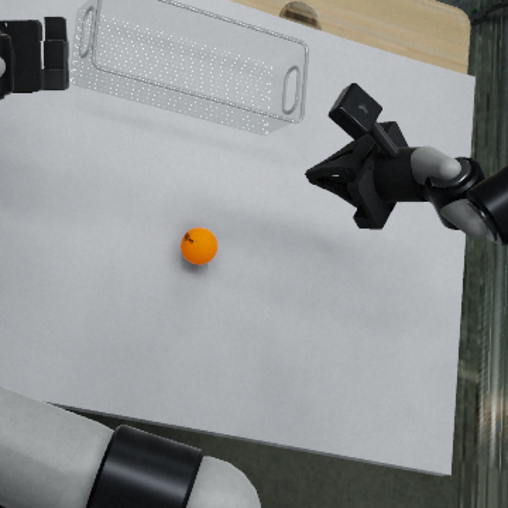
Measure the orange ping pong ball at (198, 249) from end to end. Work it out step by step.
True size ≈ 4.0 cm
Edge pixels: (198, 227), (198, 264)
Size in the image = 264 − 227 = 37 px
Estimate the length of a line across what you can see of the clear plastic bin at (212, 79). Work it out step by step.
True size ≈ 26.9 cm
Edge pixels: (74, 30), (306, 91)
Size in the image = √((306 − 74)² + (91 − 30)²) = 240 px
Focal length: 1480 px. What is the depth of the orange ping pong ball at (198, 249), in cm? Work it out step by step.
Depth = focal length × true size ÷ size in the image = 1480 × 4.0 ÷ 37 = 160.0 cm
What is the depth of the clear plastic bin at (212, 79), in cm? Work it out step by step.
Depth = focal length × true size ÷ size in the image = 1480 × 26.9 ÷ 240 = 165.9 cm
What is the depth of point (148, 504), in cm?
95.6
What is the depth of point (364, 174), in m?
1.498
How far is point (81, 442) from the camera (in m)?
0.973
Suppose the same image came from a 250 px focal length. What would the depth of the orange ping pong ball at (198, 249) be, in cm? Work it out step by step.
Depth = focal length × true size ÷ size in the image = 250 × 4.0 ÷ 37 = 27.0 cm
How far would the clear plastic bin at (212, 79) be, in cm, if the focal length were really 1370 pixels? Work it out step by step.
Depth = focal length × true size ÷ size in the image = 1370 × 26.9 ÷ 240 = 153.6 cm
